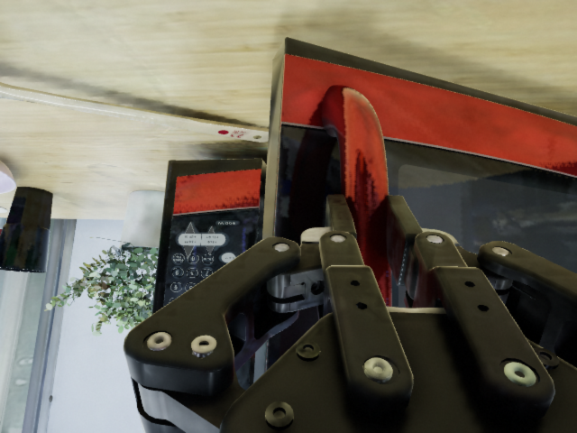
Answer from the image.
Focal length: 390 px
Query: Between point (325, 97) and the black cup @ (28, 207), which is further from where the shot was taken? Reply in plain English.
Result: Between point (325, 97) and the black cup @ (28, 207), the one that lies farther from the camera is the black cup @ (28, 207).
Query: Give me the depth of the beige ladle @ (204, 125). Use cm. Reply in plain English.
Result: The beige ladle @ (204, 125) sits 35.8 cm from the camera.
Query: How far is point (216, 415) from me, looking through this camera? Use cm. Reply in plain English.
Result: Point (216, 415) lies at roughly 7.8 cm from the camera.
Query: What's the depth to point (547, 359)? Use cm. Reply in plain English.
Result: Point (547, 359) sits 8.4 cm from the camera.
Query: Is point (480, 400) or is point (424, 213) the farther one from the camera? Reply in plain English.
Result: Of point (480, 400) and point (424, 213), the one with the larger depth is point (424, 213).
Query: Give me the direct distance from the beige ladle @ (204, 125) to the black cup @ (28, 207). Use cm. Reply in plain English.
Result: The distance of the beige ladle @ (204, 125) from the black cup @ (28, 207) is about 41.9 cm.
